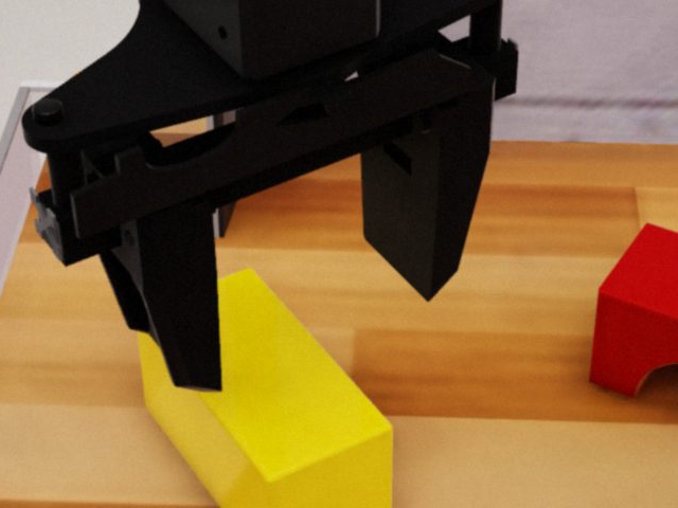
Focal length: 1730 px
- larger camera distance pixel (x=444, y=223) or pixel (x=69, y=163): pixel (x=444, y=223)
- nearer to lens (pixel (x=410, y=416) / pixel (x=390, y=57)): pixel (x=390, y=57)
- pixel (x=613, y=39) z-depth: 46.3 cm
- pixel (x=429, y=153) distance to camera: 33.6 cm
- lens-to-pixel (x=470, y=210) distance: 34.8 cm
